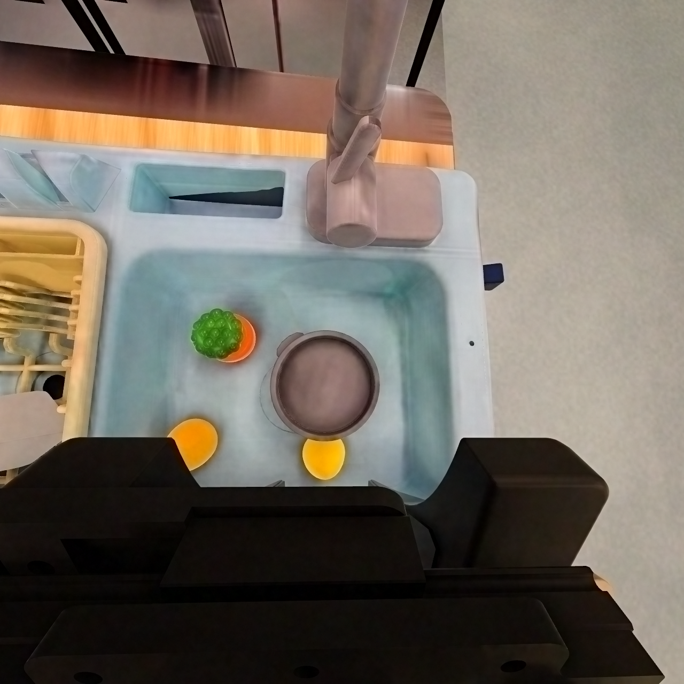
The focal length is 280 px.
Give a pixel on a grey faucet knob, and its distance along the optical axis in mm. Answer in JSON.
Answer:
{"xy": [342, 213], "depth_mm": 130}

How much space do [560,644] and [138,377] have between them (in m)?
0.215

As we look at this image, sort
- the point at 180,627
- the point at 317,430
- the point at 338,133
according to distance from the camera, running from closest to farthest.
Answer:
the point at 180,627, the point at 338,133, the point at 317,430

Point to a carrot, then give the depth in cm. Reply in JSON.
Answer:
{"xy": [216, 330], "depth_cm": 18.1}

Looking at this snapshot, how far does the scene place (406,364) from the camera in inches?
9.06

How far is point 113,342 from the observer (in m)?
0.162

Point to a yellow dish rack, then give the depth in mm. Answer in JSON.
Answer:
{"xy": [49, 269], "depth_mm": 167}

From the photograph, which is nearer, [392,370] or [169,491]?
[169,491]

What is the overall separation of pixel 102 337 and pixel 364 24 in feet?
0.621

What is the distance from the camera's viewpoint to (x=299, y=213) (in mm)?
182

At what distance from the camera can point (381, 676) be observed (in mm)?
27

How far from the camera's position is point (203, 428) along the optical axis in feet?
0.640

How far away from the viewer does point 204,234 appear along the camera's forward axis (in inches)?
6.85

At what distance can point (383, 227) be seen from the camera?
176 mm

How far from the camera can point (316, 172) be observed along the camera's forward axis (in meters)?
0.176

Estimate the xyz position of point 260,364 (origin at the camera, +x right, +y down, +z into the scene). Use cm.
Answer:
(-6.5, 1.8, 22.1)

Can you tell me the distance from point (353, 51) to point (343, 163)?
0.111ft

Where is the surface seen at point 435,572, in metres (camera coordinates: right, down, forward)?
(0.012, 0.030, 0.036)

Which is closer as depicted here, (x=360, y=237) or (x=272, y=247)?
(x=360, y=237)

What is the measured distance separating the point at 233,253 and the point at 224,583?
180mm
